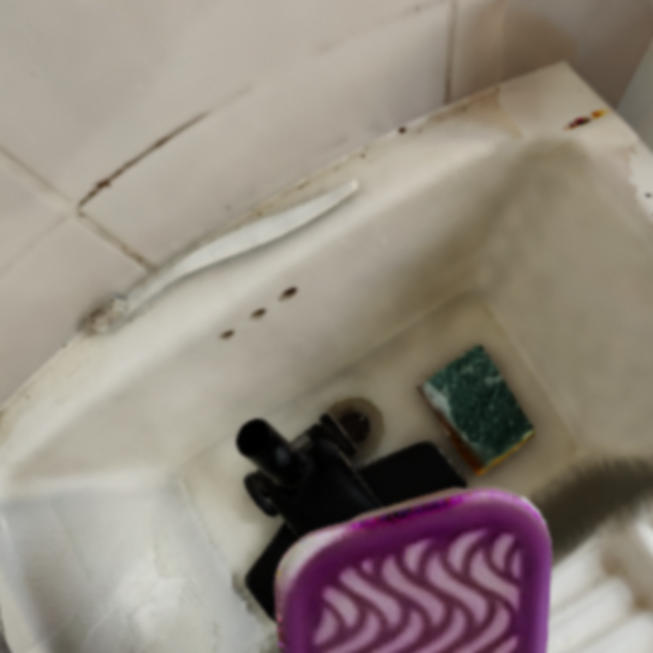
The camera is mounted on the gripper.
depth at the surface at (240, 303): 11.5 in
the surface at (222, 622) z-depth: 17.2 in
the surface at (257, 530) depth: 20.0 in
depth margin the surface at (273, 559) over the surface at (615, 244): 7.1 in
estimated depth of the surface at (205, 266): 11.5 in
estimated depth of the surface at (131, 375): 11.6 in
